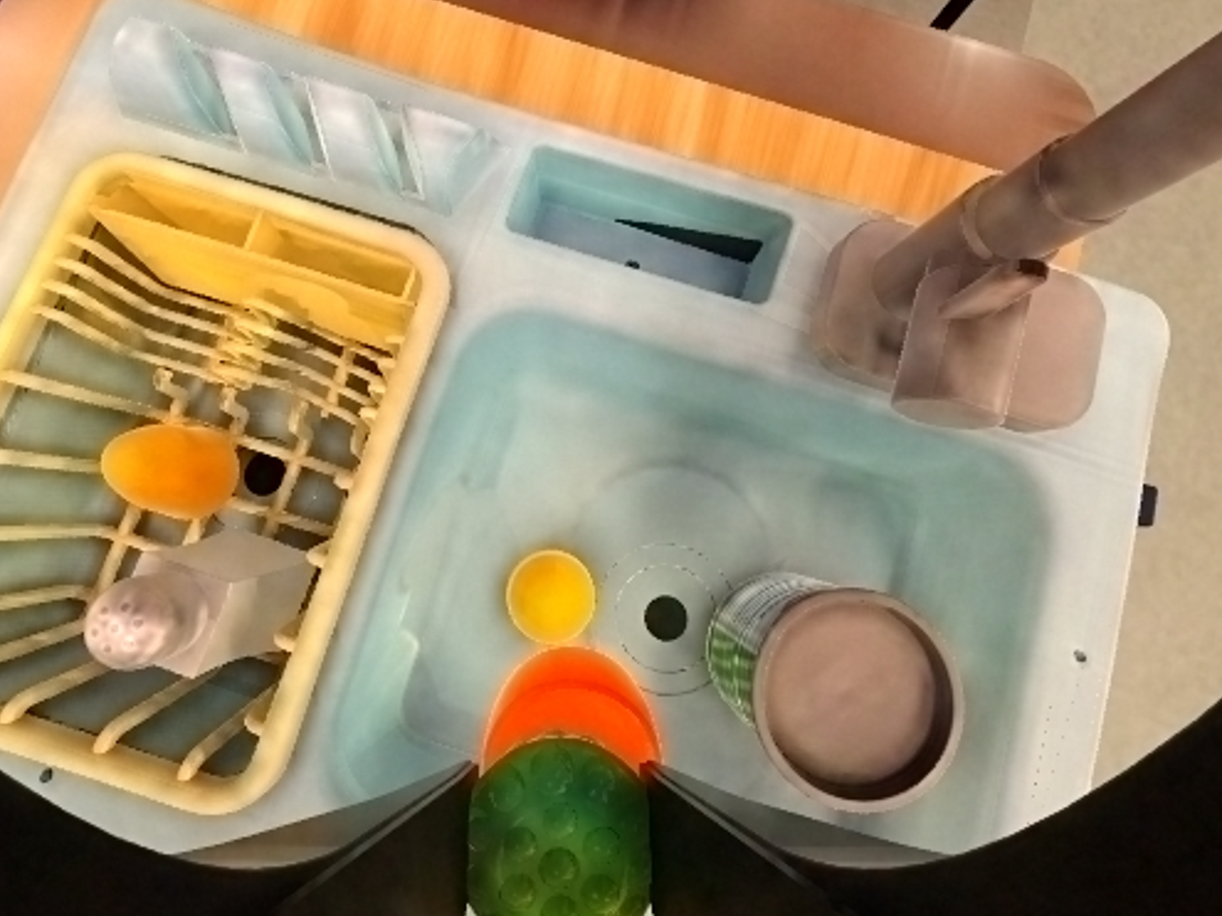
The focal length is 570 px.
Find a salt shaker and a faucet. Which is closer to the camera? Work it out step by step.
Salt shaker: at (218, 618), depth ≈ 16.9 cm
Faucet: at (956, 388), depth ≈ 13.8 cm
Compare the depths: 13.8 < 16.9
Answer: faucet
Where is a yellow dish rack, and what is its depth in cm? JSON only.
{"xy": [243, 238], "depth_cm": 21.5}
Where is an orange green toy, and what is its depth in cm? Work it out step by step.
Position in the image: (532, 788)
Edges: (471, 797), (648, 812)
Size in pixels = √((648 − 471)² + (812 − 797)²) = 178 px
Actual size ≈ 2.8 cm
Distance from the camera = focal length × actual size / size in pixels = 570 × 2.8 / 178 = 9.0 cm
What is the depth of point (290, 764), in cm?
17.1
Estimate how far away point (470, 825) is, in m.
0.089
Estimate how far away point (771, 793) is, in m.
0.225
